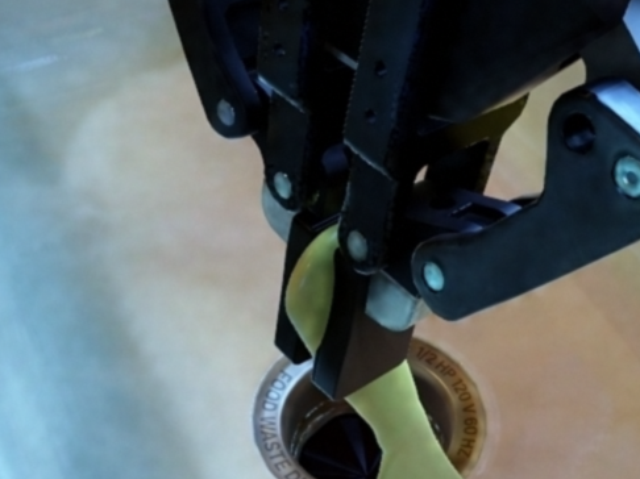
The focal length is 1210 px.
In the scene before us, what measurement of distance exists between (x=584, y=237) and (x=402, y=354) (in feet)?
0.285

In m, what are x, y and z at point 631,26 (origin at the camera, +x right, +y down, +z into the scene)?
(0.043, -0.030, 0.168)

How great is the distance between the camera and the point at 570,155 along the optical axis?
0.560 ft

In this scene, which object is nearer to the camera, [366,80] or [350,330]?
[366,80]

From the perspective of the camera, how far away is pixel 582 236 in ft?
0.573

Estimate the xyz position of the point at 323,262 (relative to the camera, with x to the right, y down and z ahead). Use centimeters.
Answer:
(0.1, 0.4, 22.6)

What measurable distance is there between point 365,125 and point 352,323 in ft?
0.162

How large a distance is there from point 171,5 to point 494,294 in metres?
0.088

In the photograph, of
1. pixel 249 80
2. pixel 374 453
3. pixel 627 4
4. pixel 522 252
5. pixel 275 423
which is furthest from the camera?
pixel 374 453

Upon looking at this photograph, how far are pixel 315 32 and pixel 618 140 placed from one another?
0.198 feet

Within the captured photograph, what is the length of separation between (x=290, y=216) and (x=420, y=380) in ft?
1.314

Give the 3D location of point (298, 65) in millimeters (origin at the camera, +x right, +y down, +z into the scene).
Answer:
(-4, -30, 205)

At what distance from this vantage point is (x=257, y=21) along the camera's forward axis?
0.241 m

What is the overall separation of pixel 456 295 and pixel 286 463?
0.395 metres

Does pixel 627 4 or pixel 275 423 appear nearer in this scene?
pixel 627 4

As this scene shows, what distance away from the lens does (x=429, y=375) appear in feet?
2.037

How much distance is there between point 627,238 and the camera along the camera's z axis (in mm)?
168

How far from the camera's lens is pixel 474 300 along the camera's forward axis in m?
0.198

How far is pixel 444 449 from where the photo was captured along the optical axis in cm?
62.2

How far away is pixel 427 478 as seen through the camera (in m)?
0.333

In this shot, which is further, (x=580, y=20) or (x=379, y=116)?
(x=379, y=116)

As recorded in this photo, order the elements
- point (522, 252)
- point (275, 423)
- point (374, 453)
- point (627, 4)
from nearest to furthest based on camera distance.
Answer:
point (627, 4) < point (522, 252) < point (275, 423) < point (374, 453)

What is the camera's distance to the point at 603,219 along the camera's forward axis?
170 millimetres
